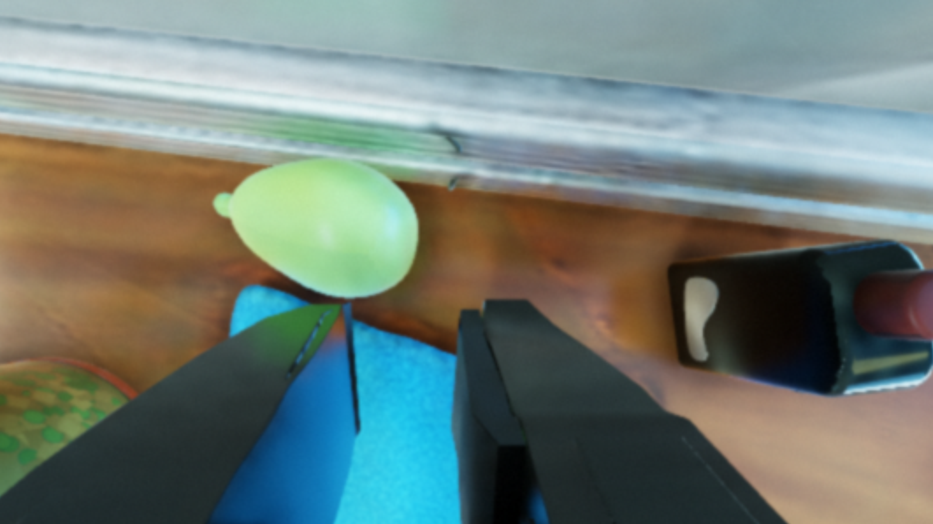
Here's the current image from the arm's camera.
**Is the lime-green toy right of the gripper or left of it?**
Left

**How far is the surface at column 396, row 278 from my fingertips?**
2.1 cm

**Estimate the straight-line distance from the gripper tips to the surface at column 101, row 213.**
9.5 cm

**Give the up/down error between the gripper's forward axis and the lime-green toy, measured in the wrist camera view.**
Up: 2.3 cm

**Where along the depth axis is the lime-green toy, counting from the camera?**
7.6 cm

